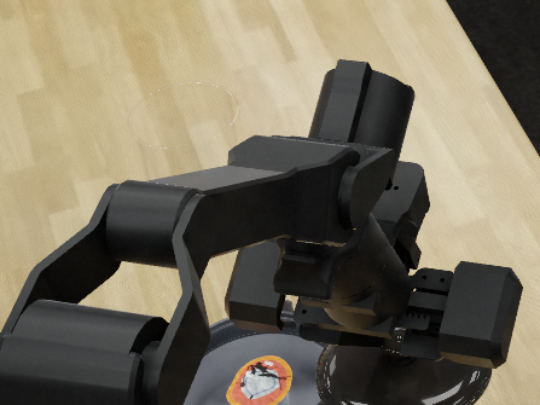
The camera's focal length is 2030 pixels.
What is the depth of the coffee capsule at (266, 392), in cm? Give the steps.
Real span ≈ 4.4 cm
Edges: (227, 392), (288, 392)
Span in pixels = 288 - 227 = 61 px
Distance from the camera = focal length × real span / span in pixels = 2030 × 4.4 / 61 = 146.4 cm
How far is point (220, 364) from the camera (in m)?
1.48
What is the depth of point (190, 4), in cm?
191.0
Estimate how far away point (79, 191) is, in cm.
170.3
